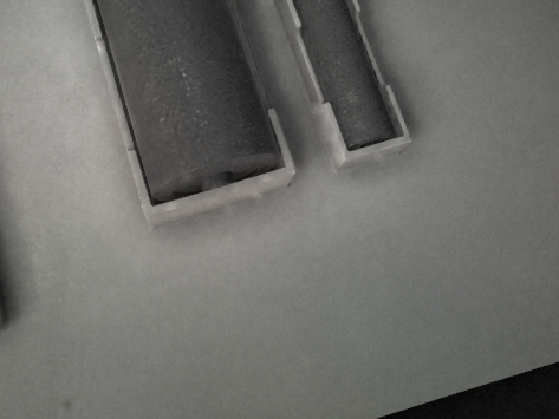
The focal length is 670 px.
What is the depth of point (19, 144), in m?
0.19
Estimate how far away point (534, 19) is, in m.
0.19
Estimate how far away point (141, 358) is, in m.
0.17
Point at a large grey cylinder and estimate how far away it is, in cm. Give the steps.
Pixel: (187, 151)
Edges: (121, 86), (243, 47)
Apparent span = sqrt((243 - 121)^2 + (86 - 47)^2) = 128 px
Real span ≈ 3.2 cm
Distance from the camera = focal length * real span / apparent span = 670 * 3.2 / 128 = 16.8 cm
